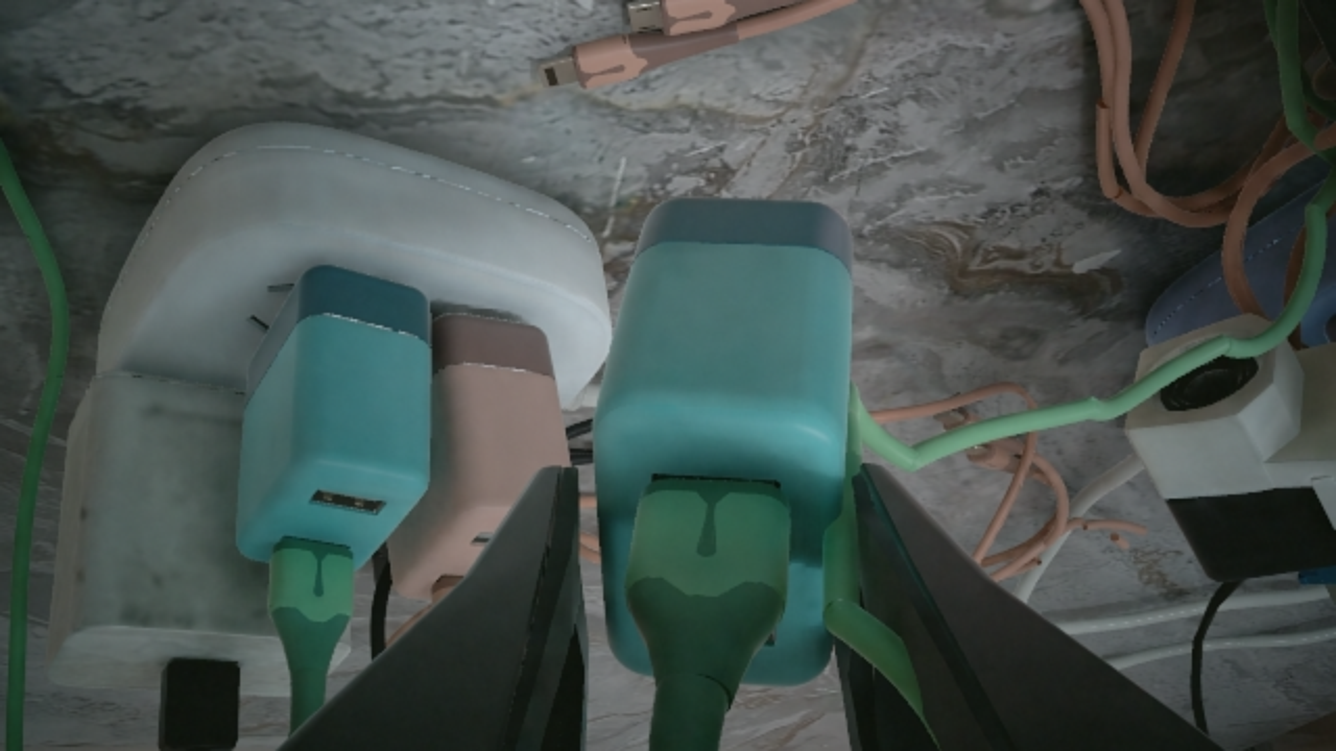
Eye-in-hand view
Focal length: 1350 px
Of the green charging cable seen at (844,530) and the white power strip cord seen at (1109,624), the camera is closer to the green charging cable.
Weighing the orange charging cable seen at (1261,165) against the teal plug seen at (358,412) for camera distance, the nearer is the teal plug.
